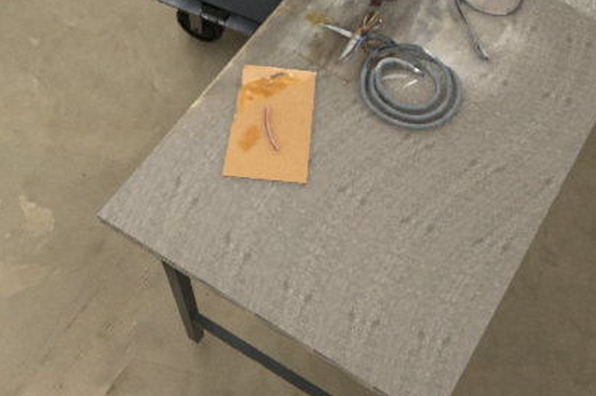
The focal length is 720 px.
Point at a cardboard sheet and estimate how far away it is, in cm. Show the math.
Location: (289, 101)
Endpoints: (232, 120), (310, 128)
Size in the image = √((310 − 232)² + (128 − 120)²) = 78 px
Actual size ≈ 18.4 cm
Depth = focal length × actual size ÷ size in the image = 720 × 18.4 ÷ 78 = 169.8 cm
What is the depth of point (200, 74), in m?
2.846
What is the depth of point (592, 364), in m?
2.597
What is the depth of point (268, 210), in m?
1.625
